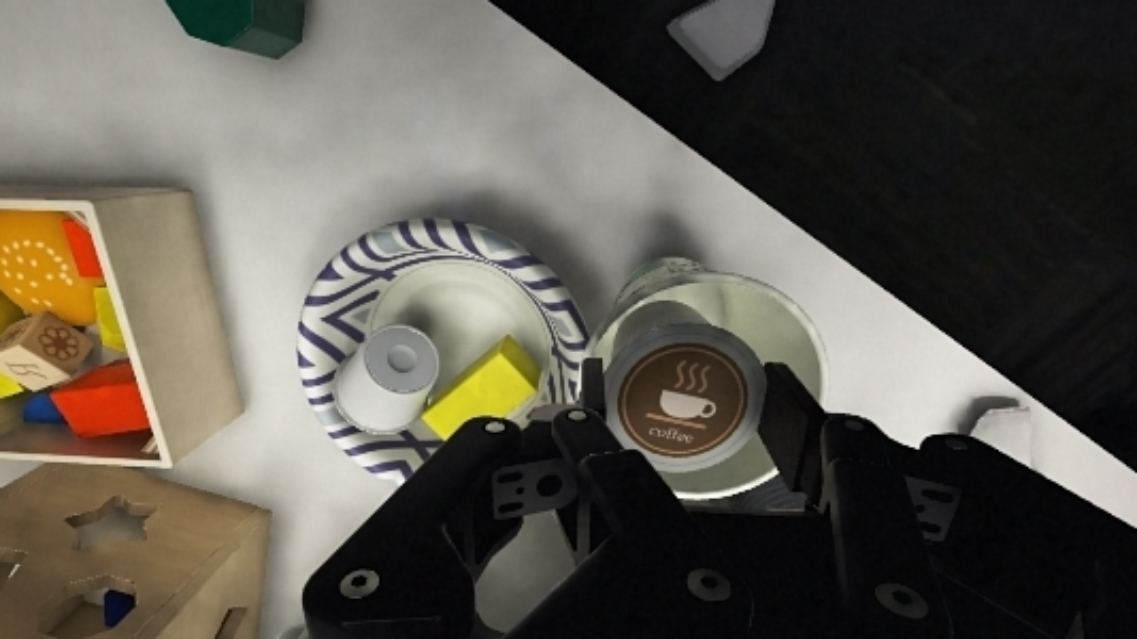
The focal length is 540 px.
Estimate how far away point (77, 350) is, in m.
0.31
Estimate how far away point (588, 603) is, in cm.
7.8
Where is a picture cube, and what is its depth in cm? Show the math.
Position in the image: (37, 350)
Edge pixels: (17, 382), (59, 319)
Apparent size = sqrt((59 - 17)^2 + (382 - 319)^2) = 76 px
Physical size ≈ 4.1 cm
Depth = focal length * physical size / apparent size = 540 * 4.1 / 76 = 29.1 cm
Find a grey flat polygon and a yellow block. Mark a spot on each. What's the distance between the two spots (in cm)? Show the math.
Grey flat polygon: pixel (750, 11), depth ≈ 81.6 cm
Yellow block: pixel (480, 382), depth ≈ 27.8 cm
Offset in the image plane ≈ 63.1 cm
Depth offset = 81.6 - 27.8 = 53.8 cm
Distance = sqrt(offset in the image plane^2 + depth offset^2) = sqrt(63.1^2 + 53.8^2) = 82.9 cm
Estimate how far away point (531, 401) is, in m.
0.31
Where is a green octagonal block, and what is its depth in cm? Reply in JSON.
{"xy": [260, 18], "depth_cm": 22.1}
